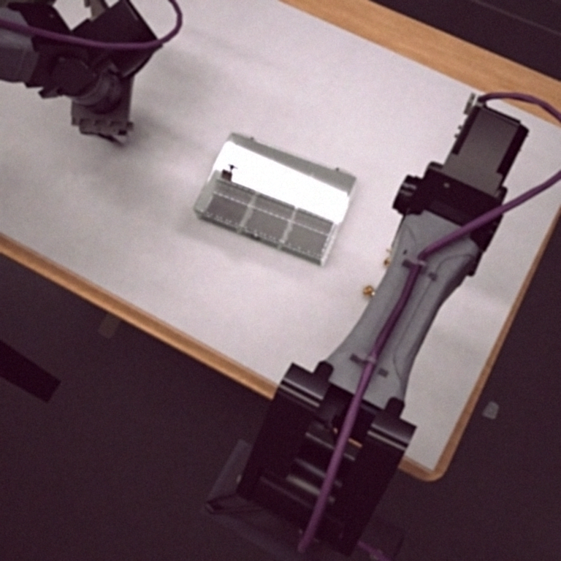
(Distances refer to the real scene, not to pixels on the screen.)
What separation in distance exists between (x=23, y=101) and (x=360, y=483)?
84.1 cm

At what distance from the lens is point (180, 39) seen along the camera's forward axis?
3.740ft

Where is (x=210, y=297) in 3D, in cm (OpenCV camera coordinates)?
(-9.1, 2.2, 100.5)

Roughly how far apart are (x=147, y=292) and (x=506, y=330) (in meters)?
0.468

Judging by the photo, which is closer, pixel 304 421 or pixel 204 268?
pixel 304 421

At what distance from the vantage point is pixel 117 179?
1.067 meters

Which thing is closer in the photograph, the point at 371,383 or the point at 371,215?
the point at 371,383

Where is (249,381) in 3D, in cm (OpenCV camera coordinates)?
(-4.0, 12.9, 98.9)

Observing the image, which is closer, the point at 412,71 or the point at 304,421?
the point at 304,421

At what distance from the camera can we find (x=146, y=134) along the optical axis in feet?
3.574

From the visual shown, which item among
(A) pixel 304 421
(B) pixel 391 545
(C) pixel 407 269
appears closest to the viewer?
(A) pixel 304 421

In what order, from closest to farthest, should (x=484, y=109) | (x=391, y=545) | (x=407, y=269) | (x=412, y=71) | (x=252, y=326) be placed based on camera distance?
(x=407, y=269) → (x=484, y=109) → (x=391, y=545) → (x=252, y=326) → (x=412, y=71)

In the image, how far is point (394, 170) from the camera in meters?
1.056

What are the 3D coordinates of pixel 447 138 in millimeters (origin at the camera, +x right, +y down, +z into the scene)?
(231, -197, 1070)

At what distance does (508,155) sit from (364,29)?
0.549m

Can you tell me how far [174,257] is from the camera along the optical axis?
3.365 feet

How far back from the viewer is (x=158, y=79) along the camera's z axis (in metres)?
1.119

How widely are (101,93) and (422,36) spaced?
51.1cm

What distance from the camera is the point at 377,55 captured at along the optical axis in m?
1.119

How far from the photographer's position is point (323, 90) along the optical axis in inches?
43.41

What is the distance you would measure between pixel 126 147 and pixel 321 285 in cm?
34.0

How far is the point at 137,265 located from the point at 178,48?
0.342 m

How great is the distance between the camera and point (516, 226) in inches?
40.27
